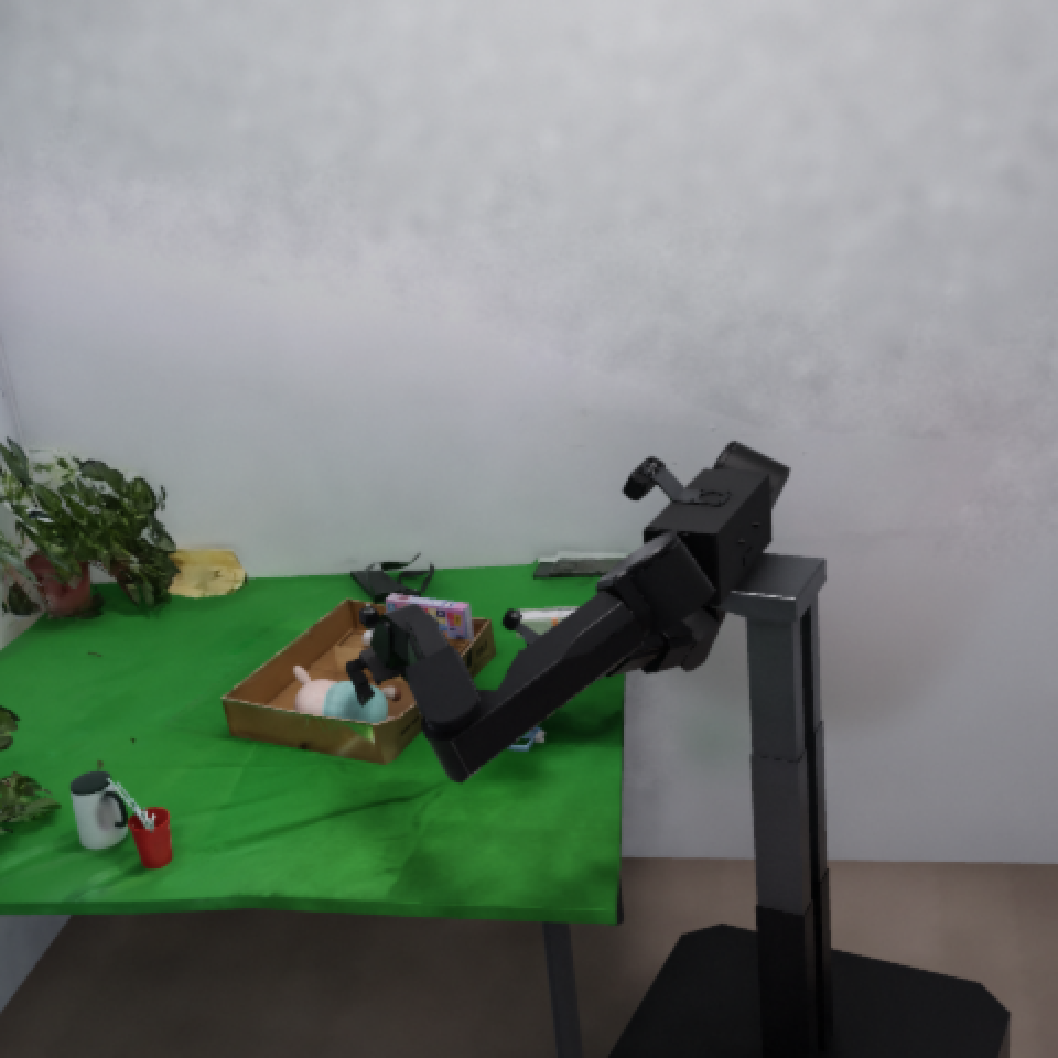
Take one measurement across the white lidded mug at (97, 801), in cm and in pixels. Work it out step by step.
Actual size ≈ 13.0 cm
Endpoints: (92, 771), (107, 848)
Apparent size = sqrt((107 - 92)^2 + (848 - 771)^2) = 78 px
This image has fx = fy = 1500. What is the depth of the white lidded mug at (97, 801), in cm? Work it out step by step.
Depth = focal length * actual size / apparent size = 1500 * 13.0 / 78 = 250.0 cm
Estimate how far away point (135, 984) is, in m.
3.446
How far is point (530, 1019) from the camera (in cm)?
315.1
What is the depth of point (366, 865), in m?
2.375
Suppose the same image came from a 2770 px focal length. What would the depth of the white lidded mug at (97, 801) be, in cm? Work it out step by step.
Depth = focal length * actual size / apparent size = 2770 * 13.0 / 78 = 461.7 cm
